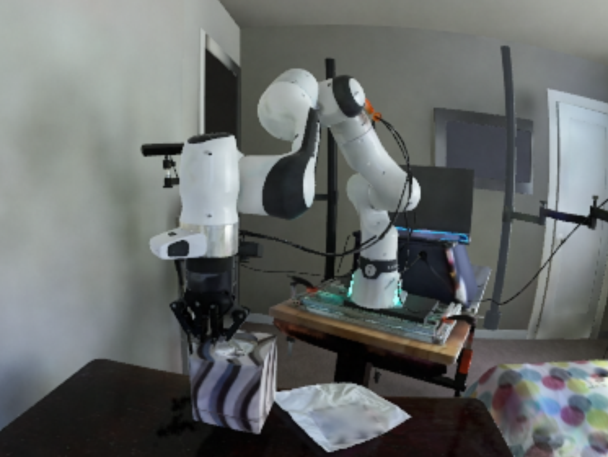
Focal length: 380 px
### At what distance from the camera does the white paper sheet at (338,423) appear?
Approximately 25.1in.

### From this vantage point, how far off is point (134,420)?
Approximately 22.4in.

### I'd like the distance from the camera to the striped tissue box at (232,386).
Approximately 20.5in.

